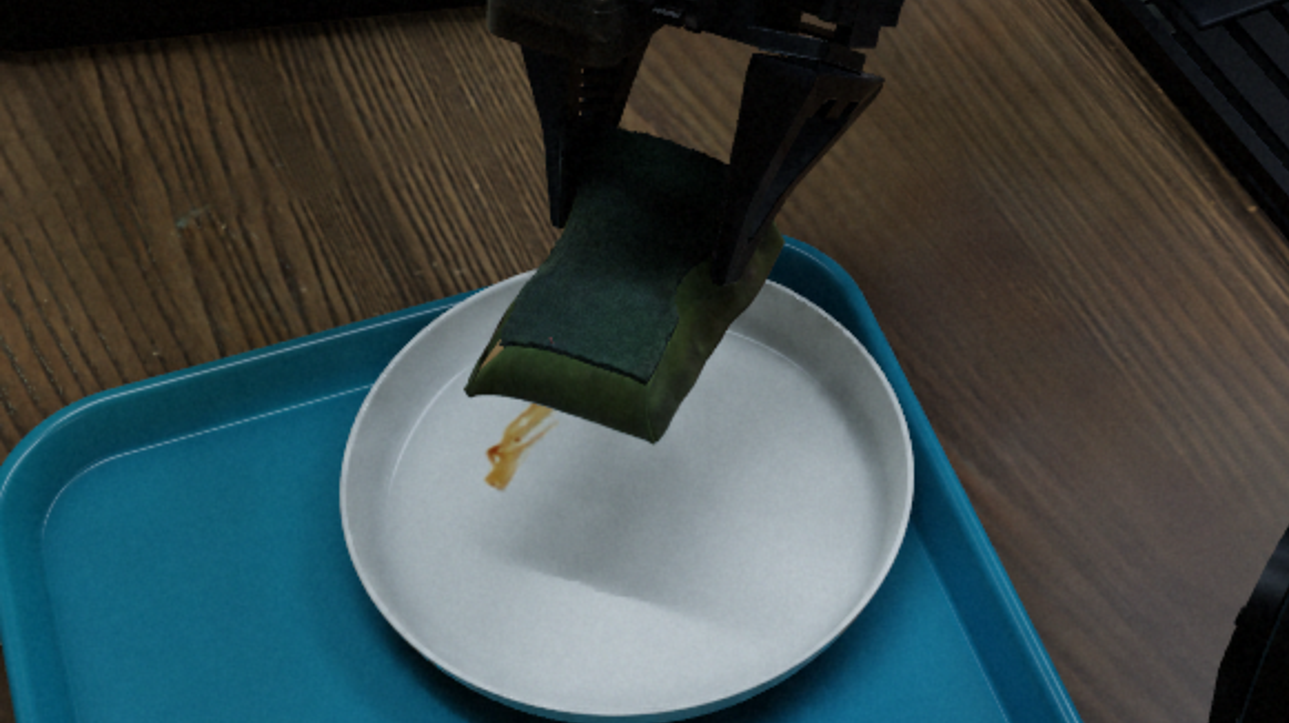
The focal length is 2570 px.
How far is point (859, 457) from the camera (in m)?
0.848
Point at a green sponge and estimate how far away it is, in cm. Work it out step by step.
Position in the image: (609, 327)
Edge pixels: (550, 253), (717, 345)
Apparent size = sqrt((717 - 550)^2 + (345 - 253)^2) = 191 px
Real size: about 5.8 cm
Distance from the camera = focal length * real size / apparent size = 2570 * 5.8 / 191 = 78.0 cm
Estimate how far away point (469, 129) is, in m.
0.967
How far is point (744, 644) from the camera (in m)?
0.801
